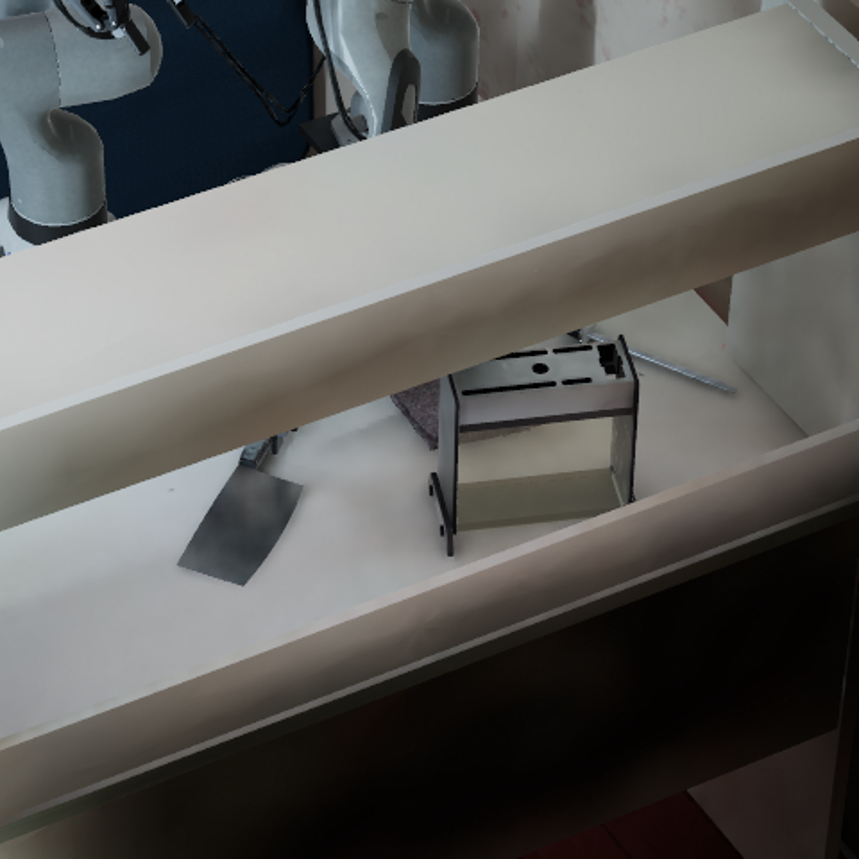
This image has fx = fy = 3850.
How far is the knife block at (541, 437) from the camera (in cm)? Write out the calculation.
Physical size ≈ 23.4 cm
Endpoints: (438, 466), (638, 411)
Size in the image = √((638 - 438)² + (466 - 411)²) = 207 px
Distance = focal length · physical size / size in the image = 3850 · 23.4 / 207 = 435.2 cm
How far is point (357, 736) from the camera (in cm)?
415.8
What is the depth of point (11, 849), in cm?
399.6
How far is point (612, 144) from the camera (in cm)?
395.6
